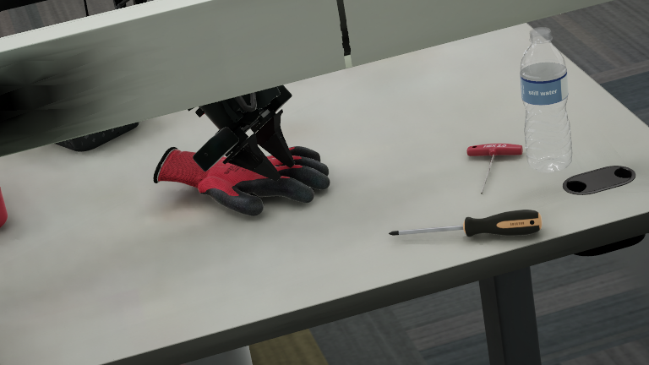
Tell me which of the point at (59,157) and the point at (432,247) sits nearer to the lens.
Answer: The point at (432,247).
depth of the point at (130,337)
[m] Round it.
Answer: 2.1 m.
Find the distance between the clear water bottle at (537,80) and the camera. [m] Round it.
Answer: 2.2 m.
